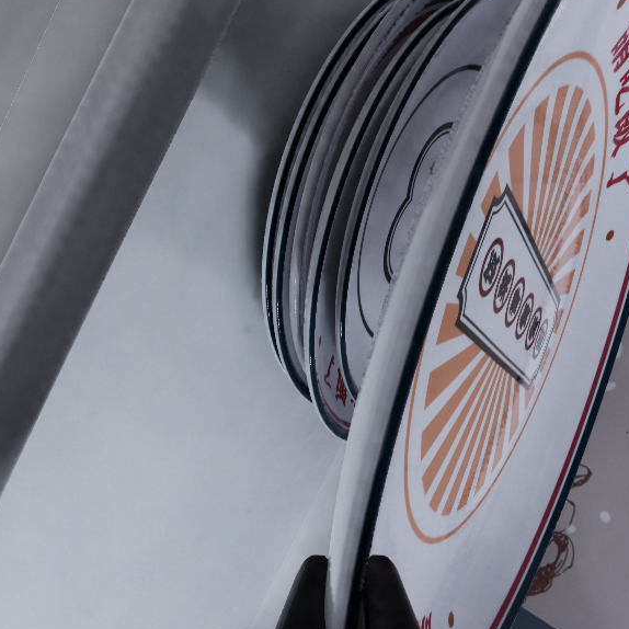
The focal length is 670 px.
Question: distance from camera to the spot at (239, 564)? Measure in centimetres. Leave out the unit.
Answer: 33.1

Question: Tell me how far into the scene the spot at (491, 33) sits, measured from the camera. Measure in centimetres. Leave out the unit.
Answer: 24.9

Question: how far is the spot at (4, 15) from the spot at (239, 564) in real life
Measure in centimetres. Leave out the unit.
Answer: 27.5

Question: need distance the spot at (523, 198) to the spot at (622, 12)
Measure in centimetres. Leave out the unit.
Answer: 4.7

